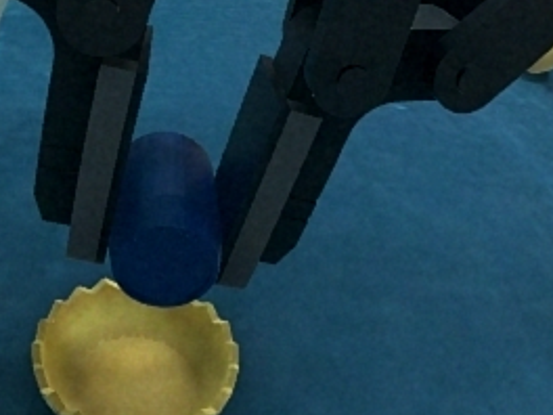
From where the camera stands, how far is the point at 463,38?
0.078 m

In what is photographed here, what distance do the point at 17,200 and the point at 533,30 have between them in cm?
16.9

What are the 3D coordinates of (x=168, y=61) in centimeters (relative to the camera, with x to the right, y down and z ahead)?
(-5.9, -7.9, 30.4)

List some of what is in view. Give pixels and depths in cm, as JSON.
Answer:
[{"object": "small yellow round shell", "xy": [122, 351], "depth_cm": 13.9}]

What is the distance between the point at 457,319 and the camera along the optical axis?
0.178 metres

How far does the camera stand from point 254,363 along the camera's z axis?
0.495 ft

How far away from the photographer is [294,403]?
142 millimetres

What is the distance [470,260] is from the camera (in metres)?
0.205

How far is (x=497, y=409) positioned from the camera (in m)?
0.149

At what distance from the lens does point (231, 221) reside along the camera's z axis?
93 millimetres

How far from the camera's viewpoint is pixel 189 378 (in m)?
0.136

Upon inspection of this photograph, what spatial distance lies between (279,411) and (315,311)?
0.039m

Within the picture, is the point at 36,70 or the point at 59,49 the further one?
the point at 36,70

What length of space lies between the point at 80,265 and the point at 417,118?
0.661 feet

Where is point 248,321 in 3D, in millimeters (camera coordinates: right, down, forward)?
(-8, 33, 163)

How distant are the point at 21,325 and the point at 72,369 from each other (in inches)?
0.99
